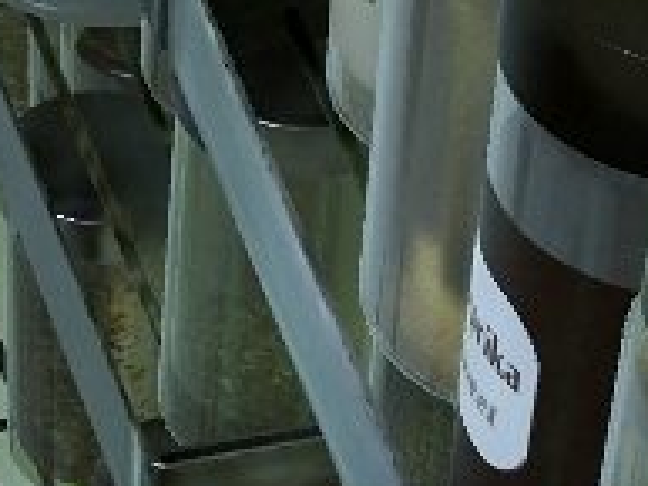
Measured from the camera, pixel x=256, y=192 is 0.615 m away.
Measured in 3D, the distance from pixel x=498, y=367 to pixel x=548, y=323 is 0.016 m.
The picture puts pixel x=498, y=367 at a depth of 0.525 m.
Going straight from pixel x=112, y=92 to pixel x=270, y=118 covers 0.198 m.
